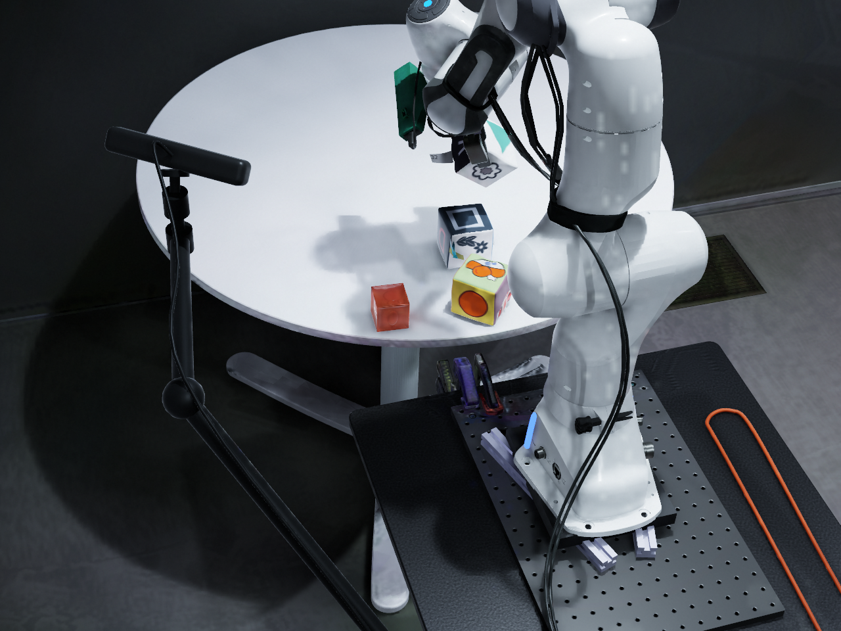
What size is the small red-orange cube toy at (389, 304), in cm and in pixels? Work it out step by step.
Real span ≈ 7.3 cm
Edge pixels: (387, 284), (392, 329)
Apparent span = √((392 - 387)² + (329 - 284)²) = 45 px
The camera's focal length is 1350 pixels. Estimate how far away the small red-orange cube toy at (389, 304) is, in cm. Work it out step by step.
Depth = focal length · real span / apparent span = 1350 · 7.3 / 45 = 219.0 cm
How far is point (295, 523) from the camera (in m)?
1.423
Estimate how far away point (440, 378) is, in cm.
212.1
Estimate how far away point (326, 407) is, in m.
3.049
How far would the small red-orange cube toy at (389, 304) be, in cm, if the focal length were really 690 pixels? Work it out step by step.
Depth = focal length · real span / apparent span = 690 · 7.3 / 45 = 111.9 cm
